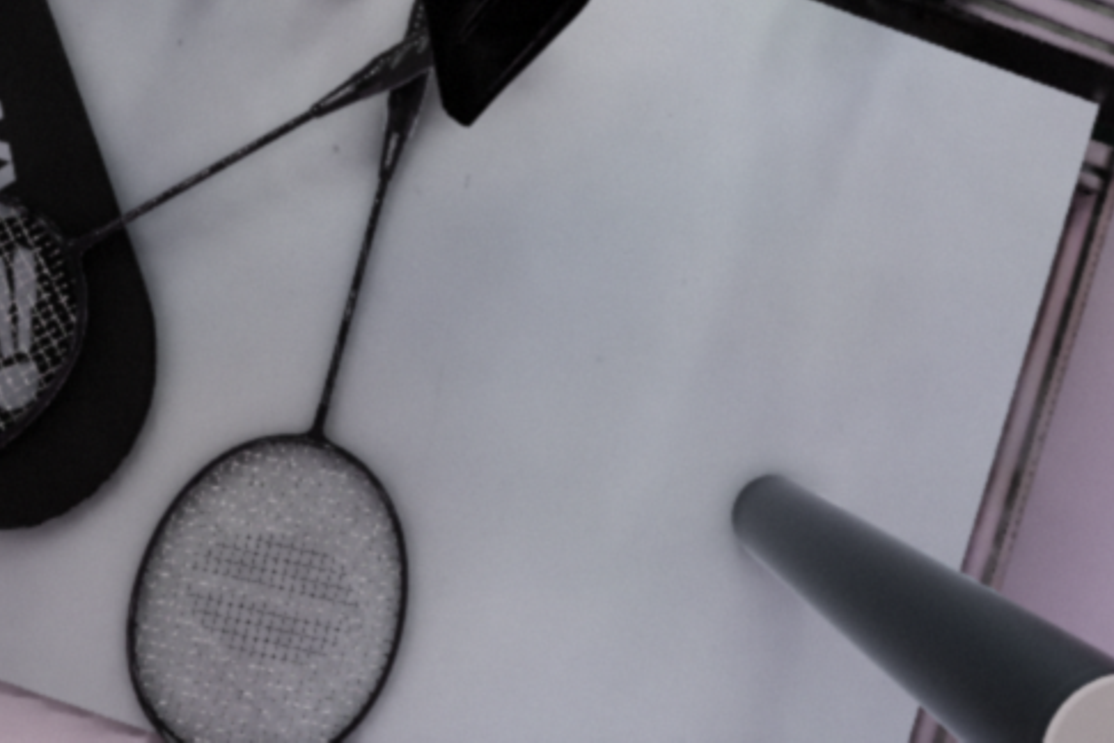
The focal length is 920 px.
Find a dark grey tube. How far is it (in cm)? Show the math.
Pixel: (906, 601)
Opposite edges: (889, 676), (950, 566)
Size in pixels = √((950 - 889)² + (676 - 566)²) = 126 px
Real size ≈ 6.4 cm
Distance from the camera = focal length × real size / size in pixels = 920 × 6.4 / 126 = 46.7 cm
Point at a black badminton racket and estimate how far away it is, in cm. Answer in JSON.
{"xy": [381, 76], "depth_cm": 67.6}
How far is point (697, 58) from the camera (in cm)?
74.5
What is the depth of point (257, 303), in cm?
71.0
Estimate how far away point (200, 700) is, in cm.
69.1
